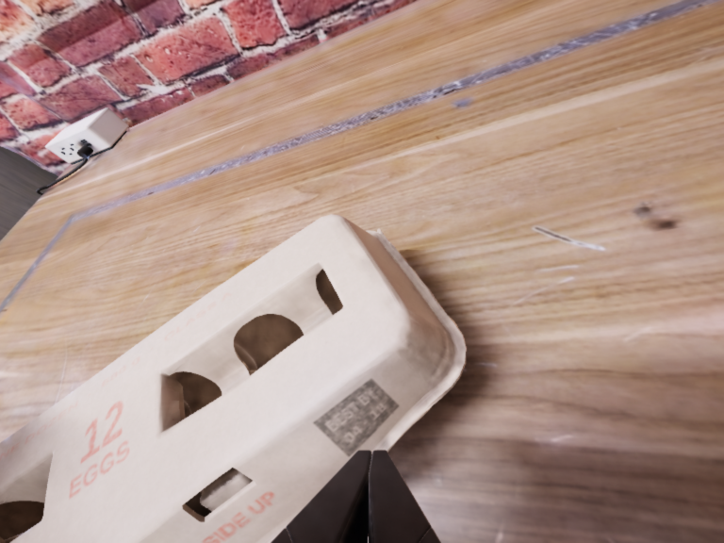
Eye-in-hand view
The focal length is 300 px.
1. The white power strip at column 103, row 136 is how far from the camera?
Approximately 64.9 centimeters.
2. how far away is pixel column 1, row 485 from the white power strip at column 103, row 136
Approximately 69.8 centimeters.
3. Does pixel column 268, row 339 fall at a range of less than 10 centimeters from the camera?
No.
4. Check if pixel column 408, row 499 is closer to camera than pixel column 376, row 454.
Yes.
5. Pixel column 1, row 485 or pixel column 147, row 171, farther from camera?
Pixel column 147, row 171.
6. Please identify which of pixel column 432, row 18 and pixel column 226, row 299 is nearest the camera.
Pixel column 226, row 299.
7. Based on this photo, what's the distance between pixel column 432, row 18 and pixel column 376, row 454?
Approximately 49.4 centimeters.
